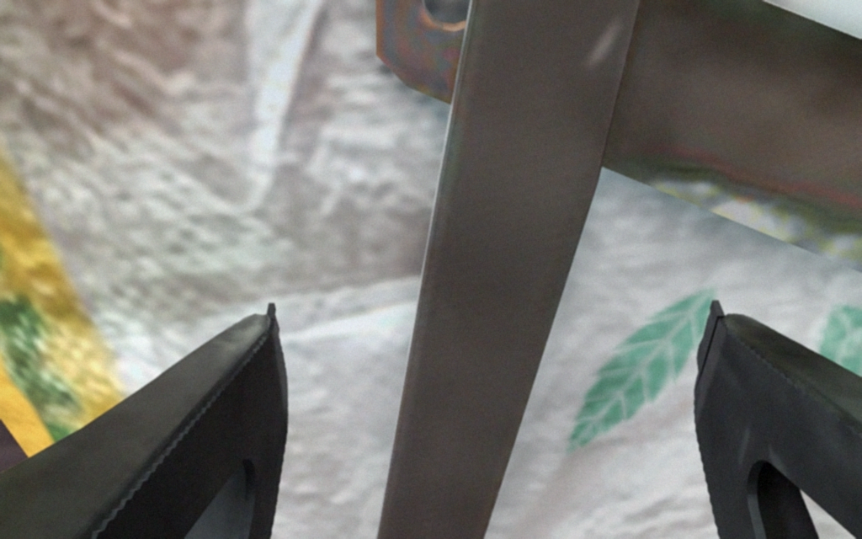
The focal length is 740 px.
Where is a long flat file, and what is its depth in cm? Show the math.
Pixel: (463, 389)
Opposite edges: (425, 254), (567, 280)
Size in the image = sqrt((567 - 425)^2 + (280 - 254)^2) = 144 px
Actual size: about 2.4 cm
Distance = focal length * actual size / size in the image = 740 * 2.4 / 144 = 12.3 cm
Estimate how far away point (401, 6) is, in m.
0.106
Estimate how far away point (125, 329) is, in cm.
13.9
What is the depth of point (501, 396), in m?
0.137
